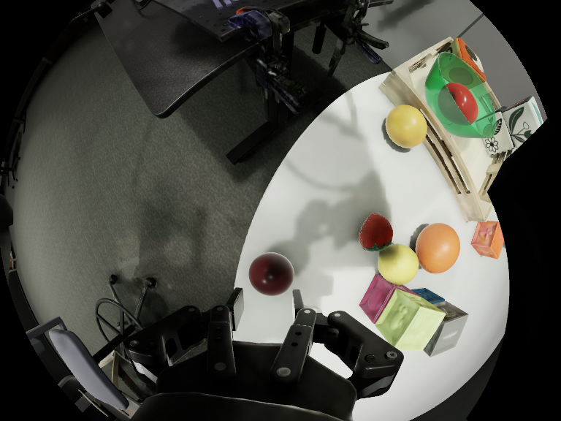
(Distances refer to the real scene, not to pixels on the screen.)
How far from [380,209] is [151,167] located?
3.916 ft

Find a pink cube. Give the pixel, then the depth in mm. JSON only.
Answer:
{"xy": [369, 307], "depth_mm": 221}

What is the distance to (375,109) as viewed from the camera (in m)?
0.241

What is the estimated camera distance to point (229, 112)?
96.4 centimetres

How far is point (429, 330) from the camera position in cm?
14.4

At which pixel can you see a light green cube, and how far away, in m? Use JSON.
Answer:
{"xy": [399, 326], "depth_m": 0.155}

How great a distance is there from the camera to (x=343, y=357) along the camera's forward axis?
0.290ft

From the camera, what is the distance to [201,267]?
99.4 centimetres

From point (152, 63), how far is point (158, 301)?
1295mm

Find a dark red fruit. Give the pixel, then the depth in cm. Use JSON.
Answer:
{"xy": [263, 271], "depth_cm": 19.6}

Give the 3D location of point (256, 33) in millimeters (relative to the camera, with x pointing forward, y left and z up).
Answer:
(174, 30, 225)

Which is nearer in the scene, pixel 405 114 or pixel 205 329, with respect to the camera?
pixel 205 329

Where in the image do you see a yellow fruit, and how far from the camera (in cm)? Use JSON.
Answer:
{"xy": [408, 129], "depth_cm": 19.3}

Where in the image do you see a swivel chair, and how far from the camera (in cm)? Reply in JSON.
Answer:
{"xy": [114, 342], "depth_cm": 62.0}

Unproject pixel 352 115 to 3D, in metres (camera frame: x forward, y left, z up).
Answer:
(0.241, -0.102, 0.134)

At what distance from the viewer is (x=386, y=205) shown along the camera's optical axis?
0.800ft

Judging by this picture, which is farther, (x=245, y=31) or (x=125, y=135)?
(x=125, y=135)

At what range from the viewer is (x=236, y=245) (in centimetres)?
99.0

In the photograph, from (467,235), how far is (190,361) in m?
0.437

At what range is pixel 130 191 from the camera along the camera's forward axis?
97.6 cm

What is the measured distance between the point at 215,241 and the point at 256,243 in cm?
81.7

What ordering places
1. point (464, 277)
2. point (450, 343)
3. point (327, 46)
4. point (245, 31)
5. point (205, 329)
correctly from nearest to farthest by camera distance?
point (205, 329) → point (450, 343) → point (245, 31) → point (464, 277) → point (327, 46)

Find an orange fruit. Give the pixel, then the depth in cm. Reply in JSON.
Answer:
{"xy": [432, 247], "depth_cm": 19.0}
